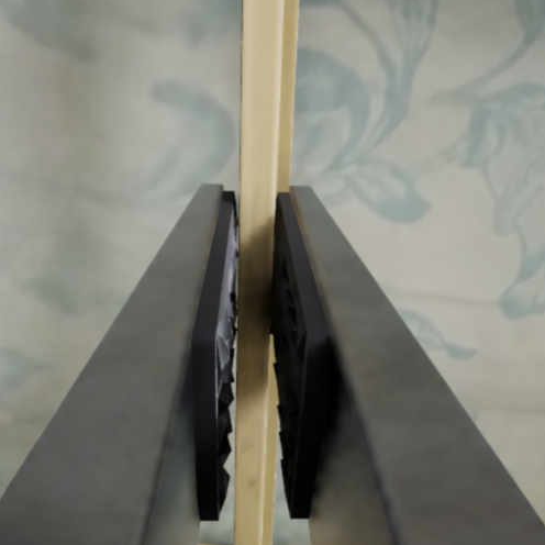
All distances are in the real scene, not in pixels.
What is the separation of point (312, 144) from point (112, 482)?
0.109 metres

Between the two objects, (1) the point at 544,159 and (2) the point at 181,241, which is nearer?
(2) the point at 181,241

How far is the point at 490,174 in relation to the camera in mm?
125

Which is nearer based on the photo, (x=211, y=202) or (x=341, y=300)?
(x=341, y=300)

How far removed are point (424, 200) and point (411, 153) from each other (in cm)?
1.5

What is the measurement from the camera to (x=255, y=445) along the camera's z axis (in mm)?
79

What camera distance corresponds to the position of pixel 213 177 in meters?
0.120

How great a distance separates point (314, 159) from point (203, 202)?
0.214ft

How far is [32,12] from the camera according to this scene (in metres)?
0.102

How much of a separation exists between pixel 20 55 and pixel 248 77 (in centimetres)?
8.2

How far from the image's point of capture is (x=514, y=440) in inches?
6.40

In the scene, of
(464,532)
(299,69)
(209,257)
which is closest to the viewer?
(464,532)

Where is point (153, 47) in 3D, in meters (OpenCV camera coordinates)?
(-0.031, -0.059, 0.107)

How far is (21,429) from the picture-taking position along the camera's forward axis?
14.7 centimetres

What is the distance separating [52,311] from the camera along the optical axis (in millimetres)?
132

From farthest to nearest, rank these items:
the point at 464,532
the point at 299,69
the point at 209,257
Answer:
the point at 299,69 > the point at 209,257 > the point at 464,532

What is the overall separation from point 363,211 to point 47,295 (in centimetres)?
10.1

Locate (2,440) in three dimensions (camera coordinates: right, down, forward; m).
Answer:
(-0.096, 0.059, 0.149)

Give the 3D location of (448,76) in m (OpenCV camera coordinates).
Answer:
(0.048, -0.054, 0.114)

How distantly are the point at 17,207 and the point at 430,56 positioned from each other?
12.3 centimetres

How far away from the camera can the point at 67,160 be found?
0.379ft

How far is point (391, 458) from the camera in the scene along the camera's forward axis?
2.4 cm
